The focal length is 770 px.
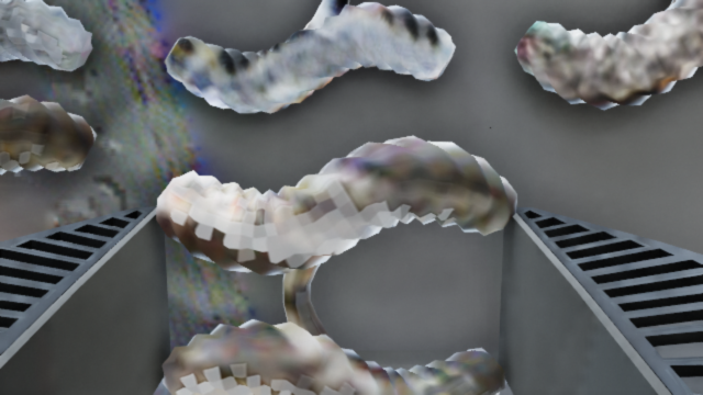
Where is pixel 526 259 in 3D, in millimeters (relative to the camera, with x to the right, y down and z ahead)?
(25, 9, 109)

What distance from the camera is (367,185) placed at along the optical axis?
0.111 meters

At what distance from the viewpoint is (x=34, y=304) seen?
8.1cm

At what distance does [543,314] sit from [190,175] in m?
0.055

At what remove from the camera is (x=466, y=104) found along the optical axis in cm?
14.5

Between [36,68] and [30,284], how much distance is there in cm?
7.0

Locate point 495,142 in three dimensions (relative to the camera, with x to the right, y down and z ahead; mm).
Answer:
(28, -11, 147)

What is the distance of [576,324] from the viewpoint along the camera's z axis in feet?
0.282

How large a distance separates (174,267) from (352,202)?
5.5cm

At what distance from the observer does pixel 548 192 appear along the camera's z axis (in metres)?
0.149

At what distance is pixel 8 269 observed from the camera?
94 millimetres

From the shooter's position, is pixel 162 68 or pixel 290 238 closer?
pixel 290 238

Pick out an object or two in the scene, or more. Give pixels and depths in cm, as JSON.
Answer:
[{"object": "bumpy h-shaped ornament", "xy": [269, 230], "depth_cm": 11.2}]

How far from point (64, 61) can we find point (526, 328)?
9.1 cm

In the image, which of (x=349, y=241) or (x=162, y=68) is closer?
(x=349, y=241)

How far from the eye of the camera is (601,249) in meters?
0.102

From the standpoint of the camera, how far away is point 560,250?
0.328 feet
